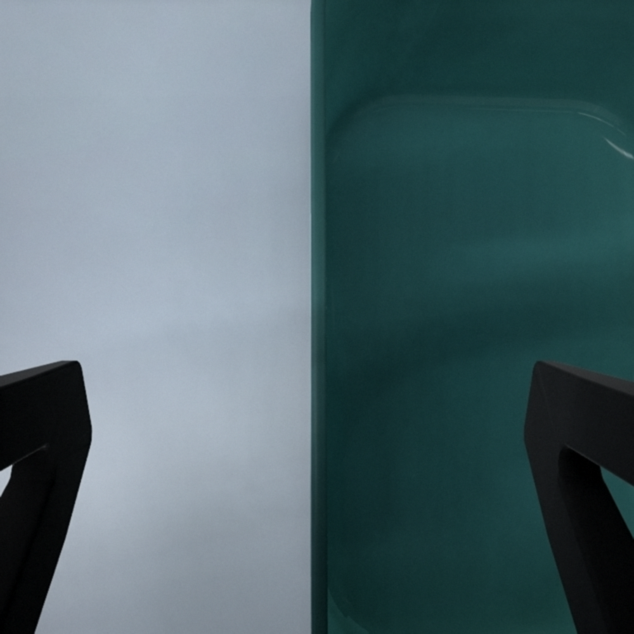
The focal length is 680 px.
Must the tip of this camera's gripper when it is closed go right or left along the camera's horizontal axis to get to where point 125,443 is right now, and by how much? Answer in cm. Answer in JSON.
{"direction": "left", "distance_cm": 7.4}

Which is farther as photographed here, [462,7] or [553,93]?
[553,93]

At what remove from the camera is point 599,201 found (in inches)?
11.45

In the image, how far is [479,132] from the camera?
11.37 inches

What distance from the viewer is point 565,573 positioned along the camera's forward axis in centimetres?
9.1

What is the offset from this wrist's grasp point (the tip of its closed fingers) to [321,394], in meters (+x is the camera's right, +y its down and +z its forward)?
(0.002, 0.002, 0.023)

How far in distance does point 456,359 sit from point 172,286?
120 millimetres

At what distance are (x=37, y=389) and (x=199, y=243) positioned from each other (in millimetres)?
195

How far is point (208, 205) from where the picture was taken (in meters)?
0.279

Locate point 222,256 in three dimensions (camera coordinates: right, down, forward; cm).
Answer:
(-3.9, -2.5, 27.8)

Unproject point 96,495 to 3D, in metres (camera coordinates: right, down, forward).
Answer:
(-0.087, 0.070, 0.266)

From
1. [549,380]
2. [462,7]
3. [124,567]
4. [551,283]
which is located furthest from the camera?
[551,283]

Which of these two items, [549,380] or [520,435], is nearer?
[549,380]

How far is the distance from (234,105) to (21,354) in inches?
5.24

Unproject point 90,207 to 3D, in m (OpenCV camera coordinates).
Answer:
(-0.092, -0.044, 0.275)

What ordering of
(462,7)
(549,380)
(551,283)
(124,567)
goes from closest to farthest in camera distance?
(549,380) < (462,7) < (124,567) < (551,283)

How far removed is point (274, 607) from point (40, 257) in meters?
0.168

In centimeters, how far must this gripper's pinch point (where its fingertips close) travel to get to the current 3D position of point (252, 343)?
17.2

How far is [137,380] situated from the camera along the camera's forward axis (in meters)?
0.271

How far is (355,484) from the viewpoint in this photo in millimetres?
272

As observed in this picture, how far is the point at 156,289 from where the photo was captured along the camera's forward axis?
0.274 m

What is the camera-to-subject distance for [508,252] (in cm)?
28.6

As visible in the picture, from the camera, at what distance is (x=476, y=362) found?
28.1cm

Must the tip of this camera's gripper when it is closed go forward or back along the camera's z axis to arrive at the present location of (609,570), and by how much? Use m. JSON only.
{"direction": "back", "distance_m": 0.022}

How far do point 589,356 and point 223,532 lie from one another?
0.550 ft

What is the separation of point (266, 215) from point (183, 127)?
0.164 feet
